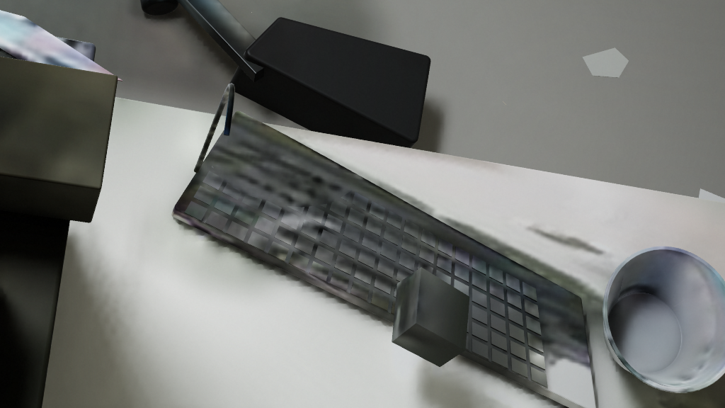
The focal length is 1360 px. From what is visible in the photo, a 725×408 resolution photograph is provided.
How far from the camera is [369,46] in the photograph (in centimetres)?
226.9

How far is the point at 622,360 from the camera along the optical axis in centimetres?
144.7

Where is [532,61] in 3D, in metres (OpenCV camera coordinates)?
(0.313, -0.262, 2.512)

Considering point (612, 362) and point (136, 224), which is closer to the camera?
point (136, 224)

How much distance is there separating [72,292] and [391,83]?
0.984 meters

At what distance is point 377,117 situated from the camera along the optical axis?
223.1 cm

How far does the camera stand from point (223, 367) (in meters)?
1.400

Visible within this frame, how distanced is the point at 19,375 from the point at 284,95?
1.363m

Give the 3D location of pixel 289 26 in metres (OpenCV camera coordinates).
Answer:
(-0.120, -0.291, 2.238)

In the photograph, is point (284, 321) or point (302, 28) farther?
point (302, 28)

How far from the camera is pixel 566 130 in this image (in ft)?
8.152

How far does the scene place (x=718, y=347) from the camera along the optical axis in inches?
59.22

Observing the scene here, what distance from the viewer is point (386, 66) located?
7.434ft

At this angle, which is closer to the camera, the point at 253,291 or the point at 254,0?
the point at 253,291

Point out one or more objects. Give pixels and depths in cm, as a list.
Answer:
- keyboard (285, 212): 144.5 cm

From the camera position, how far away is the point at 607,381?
59.65 inches

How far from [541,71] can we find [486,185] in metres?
1.002

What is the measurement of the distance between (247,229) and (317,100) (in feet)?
2.746
